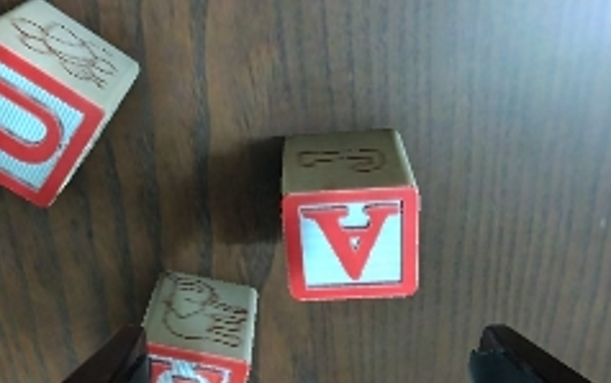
The surface at (93, 250) is how far from the camera (cm)? Just the number. -> 17.6
Tell me if the surface at (442, 371) is beyond 30 cm from the camera. -> No
depth from camera for the surface at (198, 376)
Report lengths in cm. Just the number. -> 16.0
Out of the surface at (558, 170) and the surface at (432, 320), which one is the farther away? -> surface at (432, 320)
please estimate depth for the surface at (291, 332)
Report lengths in cm. Just the number. -> 19.2
what's the real distance the surface at (442, 371) to the surface at (291, 332)
Report lengths in cm. Just the number. -> 5.1
